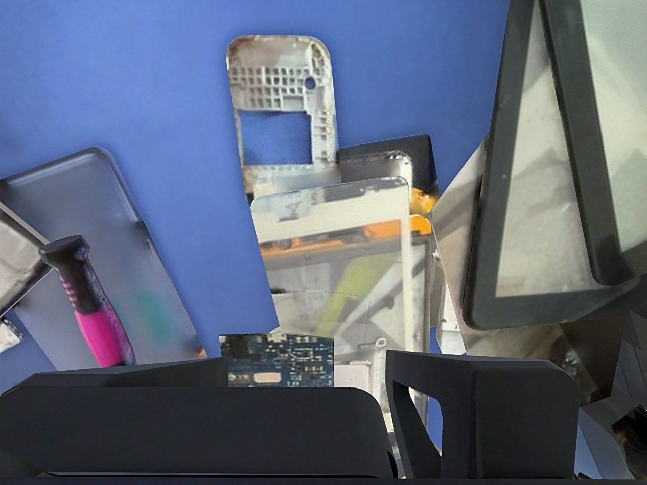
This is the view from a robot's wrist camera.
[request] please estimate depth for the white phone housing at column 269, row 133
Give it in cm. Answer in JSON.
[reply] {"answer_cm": 15.7}
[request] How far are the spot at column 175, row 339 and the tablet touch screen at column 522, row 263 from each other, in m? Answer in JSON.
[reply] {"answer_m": 0.173}
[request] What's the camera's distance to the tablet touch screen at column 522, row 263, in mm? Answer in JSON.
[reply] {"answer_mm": 165}
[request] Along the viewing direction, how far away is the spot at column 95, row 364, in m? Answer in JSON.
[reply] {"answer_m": 0.188}
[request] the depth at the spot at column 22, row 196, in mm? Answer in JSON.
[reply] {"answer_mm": 159}
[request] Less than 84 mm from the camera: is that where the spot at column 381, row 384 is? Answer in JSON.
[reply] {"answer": false}
